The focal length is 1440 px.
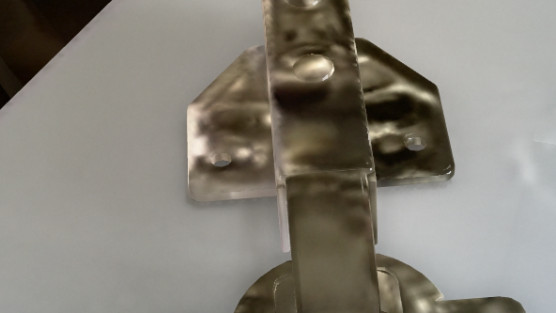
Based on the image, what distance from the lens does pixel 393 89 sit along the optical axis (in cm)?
30.7

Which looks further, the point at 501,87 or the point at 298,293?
the point at 501,87

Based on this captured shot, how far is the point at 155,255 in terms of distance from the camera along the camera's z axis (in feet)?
0.916

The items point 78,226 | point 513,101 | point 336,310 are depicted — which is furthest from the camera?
point 513,101

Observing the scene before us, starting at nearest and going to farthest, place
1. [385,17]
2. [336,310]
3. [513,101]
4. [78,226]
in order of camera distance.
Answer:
1. [336,310]
2. [78,226]
3. [513,101]
4. [385,17]

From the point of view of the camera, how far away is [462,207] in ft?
0.932

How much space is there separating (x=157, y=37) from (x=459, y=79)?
0.071 meters

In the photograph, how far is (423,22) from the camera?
33.0cm

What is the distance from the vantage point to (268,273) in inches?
10.17

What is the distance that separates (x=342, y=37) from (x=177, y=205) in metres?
0.048

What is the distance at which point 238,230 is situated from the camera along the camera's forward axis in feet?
0.928

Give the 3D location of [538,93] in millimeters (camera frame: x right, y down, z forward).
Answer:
(56, -13, 309)

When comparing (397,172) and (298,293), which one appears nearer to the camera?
(298,293)

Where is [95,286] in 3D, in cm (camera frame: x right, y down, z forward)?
(-3.5, 2.5, 27.4)

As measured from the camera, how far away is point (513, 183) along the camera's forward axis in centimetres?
28.8

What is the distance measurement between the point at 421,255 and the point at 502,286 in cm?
1.7

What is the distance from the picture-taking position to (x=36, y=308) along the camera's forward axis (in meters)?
0.271

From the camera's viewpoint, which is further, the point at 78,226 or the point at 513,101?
the point at 513,101

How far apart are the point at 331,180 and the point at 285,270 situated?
1.8 centimetres

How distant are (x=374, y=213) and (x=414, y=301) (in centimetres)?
2.3

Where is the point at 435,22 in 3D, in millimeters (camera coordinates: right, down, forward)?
(36, -31, 330)

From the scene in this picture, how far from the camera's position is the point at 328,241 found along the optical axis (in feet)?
0.842

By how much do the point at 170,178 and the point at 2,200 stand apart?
35 mm
